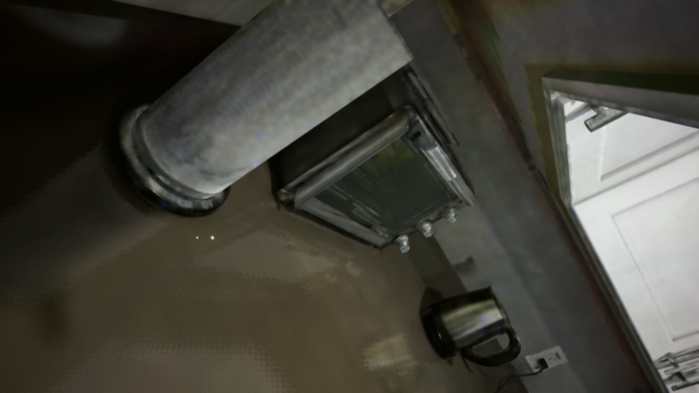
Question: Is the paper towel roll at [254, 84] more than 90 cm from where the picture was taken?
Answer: no

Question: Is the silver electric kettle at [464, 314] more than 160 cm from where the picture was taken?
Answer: no

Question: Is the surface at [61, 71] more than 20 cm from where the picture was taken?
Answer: yes

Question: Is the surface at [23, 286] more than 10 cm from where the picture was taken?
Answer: yes

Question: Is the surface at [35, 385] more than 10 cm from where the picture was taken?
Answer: yes

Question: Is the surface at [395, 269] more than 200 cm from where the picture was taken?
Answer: no

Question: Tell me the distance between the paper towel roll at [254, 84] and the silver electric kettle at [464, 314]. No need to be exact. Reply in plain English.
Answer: It comes to 83 cm.

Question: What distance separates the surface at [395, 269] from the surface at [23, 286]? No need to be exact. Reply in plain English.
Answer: Estimated: 87 cm.

